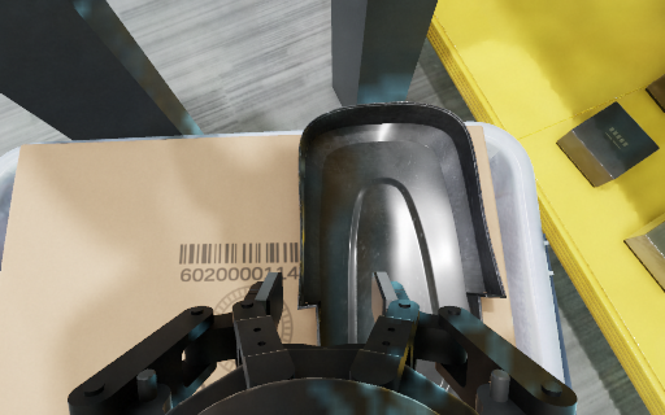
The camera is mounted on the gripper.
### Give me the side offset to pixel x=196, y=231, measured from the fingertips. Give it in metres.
Roughly 0.114 metres left for pixel x=196, y=231.

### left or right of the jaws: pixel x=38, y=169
Confirmed: left.

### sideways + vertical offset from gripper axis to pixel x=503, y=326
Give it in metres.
Shift 0.141 metres right and 0.073 metres down.

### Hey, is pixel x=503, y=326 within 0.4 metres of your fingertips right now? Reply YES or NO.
YES.

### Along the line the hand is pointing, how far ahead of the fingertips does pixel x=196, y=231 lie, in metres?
Roughly 0.136 metres.

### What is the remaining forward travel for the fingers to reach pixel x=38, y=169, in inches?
About 6.3 inches along the axis.

